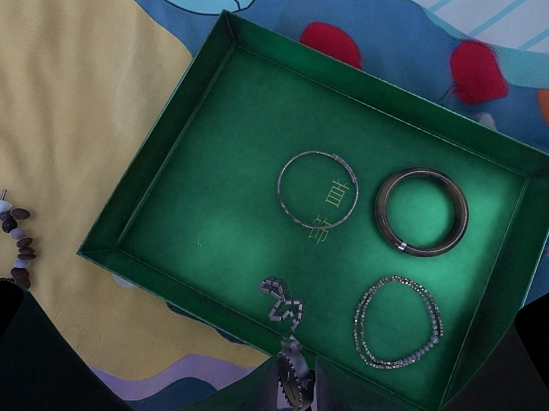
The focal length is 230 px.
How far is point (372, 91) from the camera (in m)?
0.195
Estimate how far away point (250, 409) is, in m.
0.051
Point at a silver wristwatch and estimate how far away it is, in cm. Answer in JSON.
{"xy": [298, 382], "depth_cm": 8.8}
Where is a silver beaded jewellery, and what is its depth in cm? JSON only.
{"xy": [413, 357], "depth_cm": 18.2}
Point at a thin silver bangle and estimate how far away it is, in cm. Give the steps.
Position in the image: (354, 177)
Opposite edges: (277, 183), (357, 197)
Span in pixels = √((357 − 277)² + (197 − 183)²) = 81 px
Real span ≈ 6.9 cm
Distance from the camera = focal length × real span ÷ span in pixels = 230 × 6.9 ÷ 81 = 19.6 cm
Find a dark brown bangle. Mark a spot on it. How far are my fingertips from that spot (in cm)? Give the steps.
Where the fingertips would meet: at (295, 363), depth ≈ 10.4 cm
Dark brown bangle: at (448, 183), depth ≈ 19.2 cm
Forward = object depth − fingertip depth = 19.2 − 10.4 = 8.8 cm
Right of the fingertips ≈ 12.5 cm
Down from the fingertips ≈ -8.9 cm
Straight-line distance = √(forward² + right² + down²) = √(8.8² + 12.5² + (-8.9)²) = 17.7 cm
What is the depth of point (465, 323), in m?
0.188
